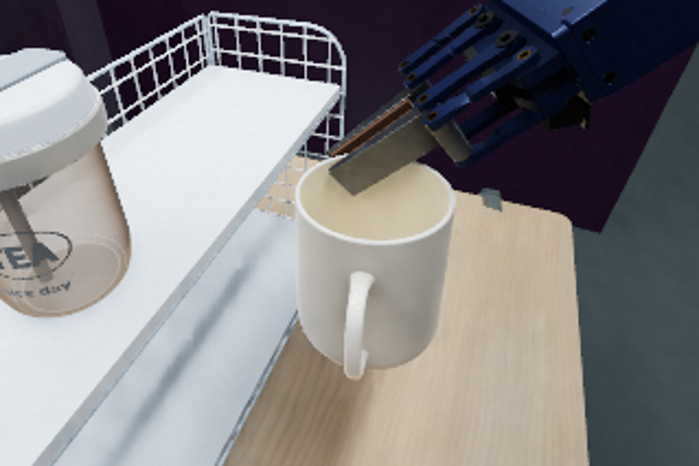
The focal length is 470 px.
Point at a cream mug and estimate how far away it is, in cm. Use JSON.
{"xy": [393, 252], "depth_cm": 20.2}
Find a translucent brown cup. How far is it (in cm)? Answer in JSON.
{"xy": [64, 187], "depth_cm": 19.5}
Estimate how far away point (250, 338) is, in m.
0.446
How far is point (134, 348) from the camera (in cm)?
22.8
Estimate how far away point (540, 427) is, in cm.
38.5
